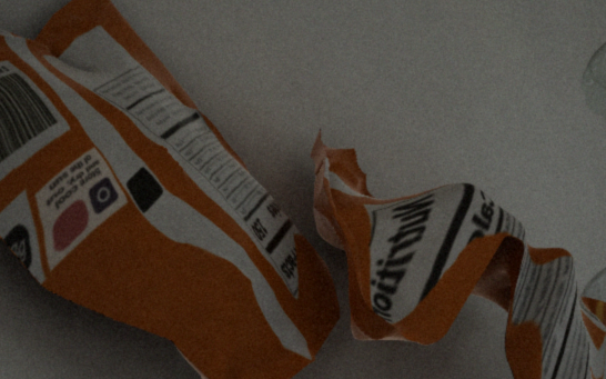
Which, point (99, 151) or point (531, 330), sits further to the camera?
point (531, 330)

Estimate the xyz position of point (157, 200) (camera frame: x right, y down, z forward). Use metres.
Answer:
(-0.043, 0.003, 0.443)

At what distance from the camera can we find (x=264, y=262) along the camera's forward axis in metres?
0.462

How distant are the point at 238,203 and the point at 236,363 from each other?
0.065m

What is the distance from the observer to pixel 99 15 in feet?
1.671

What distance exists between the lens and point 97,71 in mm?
484

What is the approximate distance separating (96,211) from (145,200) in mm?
19

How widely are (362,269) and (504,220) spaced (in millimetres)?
60

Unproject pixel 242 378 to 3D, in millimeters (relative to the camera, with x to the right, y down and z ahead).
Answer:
(-17, 53, 422)

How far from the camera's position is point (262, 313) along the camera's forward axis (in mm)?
443

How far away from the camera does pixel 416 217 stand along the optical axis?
484mm

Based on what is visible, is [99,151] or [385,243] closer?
[99,151]

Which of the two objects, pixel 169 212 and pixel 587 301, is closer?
pixel 169 212

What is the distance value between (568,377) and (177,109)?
15.6 centimetres

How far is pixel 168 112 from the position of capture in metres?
0.484

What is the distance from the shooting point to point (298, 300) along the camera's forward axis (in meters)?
0.469

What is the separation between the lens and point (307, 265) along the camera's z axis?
488 mm
